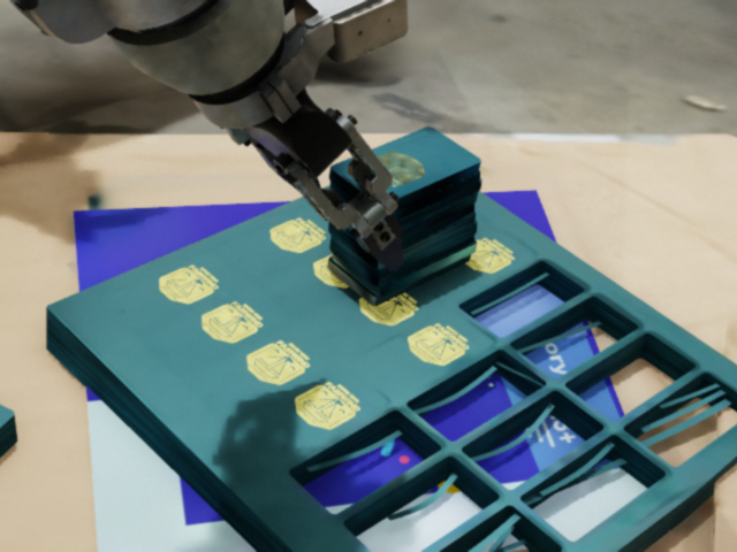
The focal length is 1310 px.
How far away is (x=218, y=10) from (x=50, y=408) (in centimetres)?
34.3

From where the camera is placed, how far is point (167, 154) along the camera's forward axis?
3.294ft

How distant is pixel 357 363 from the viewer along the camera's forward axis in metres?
0.80

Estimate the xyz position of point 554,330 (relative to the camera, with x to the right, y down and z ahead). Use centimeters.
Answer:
(12.2, 3.6, 86.0)

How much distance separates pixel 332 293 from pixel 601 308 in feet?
0.59

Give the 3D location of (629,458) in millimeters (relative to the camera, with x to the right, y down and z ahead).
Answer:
(153, 107, 768)

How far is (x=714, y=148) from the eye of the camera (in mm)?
1074

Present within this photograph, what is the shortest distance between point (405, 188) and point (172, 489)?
0.23m

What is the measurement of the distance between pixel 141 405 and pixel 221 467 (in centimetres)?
7.1

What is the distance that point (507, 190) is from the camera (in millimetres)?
1003

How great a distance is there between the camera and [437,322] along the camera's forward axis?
2.743 ft

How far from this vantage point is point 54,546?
2.304 ft

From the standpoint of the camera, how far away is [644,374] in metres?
0.85

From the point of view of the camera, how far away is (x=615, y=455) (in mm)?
777

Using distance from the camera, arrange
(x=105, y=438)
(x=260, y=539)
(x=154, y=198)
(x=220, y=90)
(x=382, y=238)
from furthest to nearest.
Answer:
(x=154, y=198) > (x=105, y=438) > (x=260, y=539) > (x=382, y=238) > (x=220, y=90)

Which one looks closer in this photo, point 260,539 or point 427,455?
point 260,539

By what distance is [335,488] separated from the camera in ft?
2.45

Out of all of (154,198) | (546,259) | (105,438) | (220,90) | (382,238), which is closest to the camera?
(220,90)

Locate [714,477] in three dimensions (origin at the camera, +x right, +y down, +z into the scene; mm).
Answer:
(199, 116, 752)

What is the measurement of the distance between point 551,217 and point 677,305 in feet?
0.40

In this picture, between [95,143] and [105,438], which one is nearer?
[105,438]

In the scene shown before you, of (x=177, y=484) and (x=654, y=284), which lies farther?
(x=654, y=284)

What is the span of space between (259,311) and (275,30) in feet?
1.00
